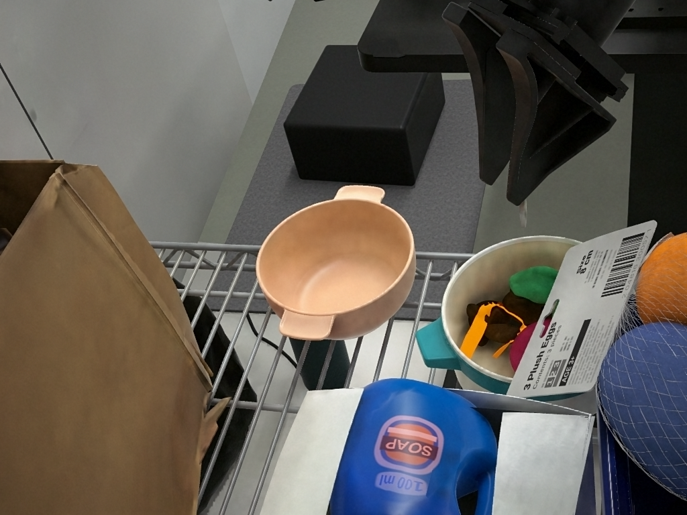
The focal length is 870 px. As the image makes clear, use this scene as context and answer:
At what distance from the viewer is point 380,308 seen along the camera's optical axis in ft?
2.012

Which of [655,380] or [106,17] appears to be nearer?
[655,380]

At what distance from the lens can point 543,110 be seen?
20.57 inches

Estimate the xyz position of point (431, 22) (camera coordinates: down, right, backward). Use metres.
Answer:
(-0.233, 0.087, -0.866)

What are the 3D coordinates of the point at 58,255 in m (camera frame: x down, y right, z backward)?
(-0.001, -0.162, -0.498)

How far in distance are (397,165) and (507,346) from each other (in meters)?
1.233

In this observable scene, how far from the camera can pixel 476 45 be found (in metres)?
0.522

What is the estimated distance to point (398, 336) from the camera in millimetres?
1598

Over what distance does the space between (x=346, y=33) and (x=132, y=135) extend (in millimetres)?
925

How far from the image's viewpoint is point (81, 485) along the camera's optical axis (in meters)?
0.482

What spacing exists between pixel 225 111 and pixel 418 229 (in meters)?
0.579

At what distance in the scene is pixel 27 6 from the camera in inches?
51.75

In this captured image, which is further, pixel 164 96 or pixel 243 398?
pixel 164 96

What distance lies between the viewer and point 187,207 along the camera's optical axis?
1839mm

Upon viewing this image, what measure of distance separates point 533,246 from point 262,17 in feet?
5.952

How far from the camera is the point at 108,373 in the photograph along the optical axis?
1.706 ft

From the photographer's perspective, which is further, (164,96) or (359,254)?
(164,96)
